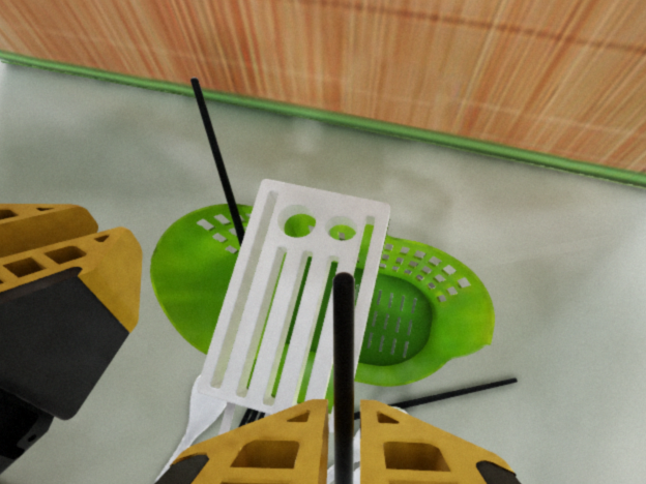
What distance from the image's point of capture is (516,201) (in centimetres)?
36.3

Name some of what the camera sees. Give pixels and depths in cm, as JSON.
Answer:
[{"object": "green cutlery caddy", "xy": [430, 343], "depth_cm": 31.3}, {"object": "white cutlery insert", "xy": [309, 200], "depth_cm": 18.5}, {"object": "black chopstick", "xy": [469, 391], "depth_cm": 31.8}]

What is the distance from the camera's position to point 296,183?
0.399 meters

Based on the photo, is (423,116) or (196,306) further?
(423,116)

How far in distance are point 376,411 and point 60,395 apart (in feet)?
0.366

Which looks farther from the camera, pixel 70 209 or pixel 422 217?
pixel 422 217

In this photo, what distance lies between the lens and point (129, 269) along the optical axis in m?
0.138

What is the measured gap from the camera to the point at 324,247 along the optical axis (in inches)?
6.98

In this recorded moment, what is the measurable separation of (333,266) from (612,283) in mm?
291

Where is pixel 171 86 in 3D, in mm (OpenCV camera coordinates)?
(-195, -202, 439)

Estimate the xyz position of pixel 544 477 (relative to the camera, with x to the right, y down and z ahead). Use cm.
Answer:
(20.7, 22.0, 29.9)

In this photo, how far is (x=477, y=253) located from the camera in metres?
0.354

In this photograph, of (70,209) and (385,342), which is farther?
(385,342)

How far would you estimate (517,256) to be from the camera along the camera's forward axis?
34.8 centimetres

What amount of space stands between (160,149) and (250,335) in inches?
13.84

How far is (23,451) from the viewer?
0.392 ft

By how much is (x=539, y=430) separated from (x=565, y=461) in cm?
3.3

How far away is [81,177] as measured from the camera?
1.427 feet
